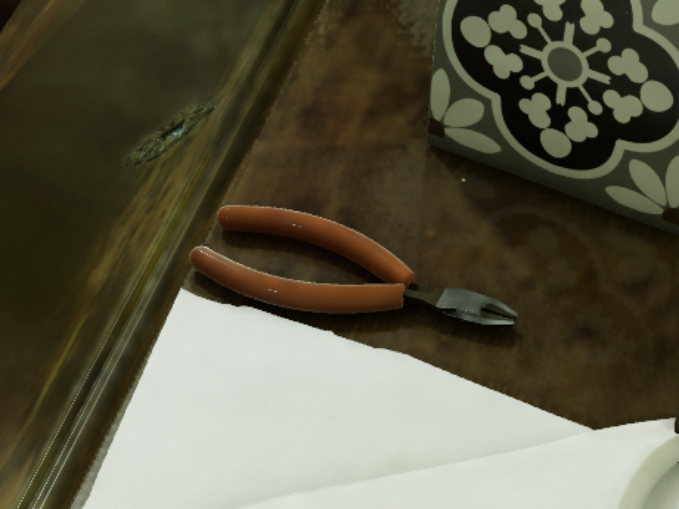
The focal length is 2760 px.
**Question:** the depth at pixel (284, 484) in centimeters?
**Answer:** 96.7 cm

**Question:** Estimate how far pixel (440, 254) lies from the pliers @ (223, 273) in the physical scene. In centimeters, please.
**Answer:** 8.8 cm

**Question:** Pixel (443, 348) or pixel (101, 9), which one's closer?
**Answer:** pixel (443, 348)

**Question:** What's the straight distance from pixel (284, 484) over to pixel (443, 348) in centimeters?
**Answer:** 9.7 cm

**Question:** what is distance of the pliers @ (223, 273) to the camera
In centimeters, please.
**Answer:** 104.4 cm

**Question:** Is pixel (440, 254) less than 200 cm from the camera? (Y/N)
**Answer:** Y

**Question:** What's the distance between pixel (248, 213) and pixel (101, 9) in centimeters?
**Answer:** 40.2 cm

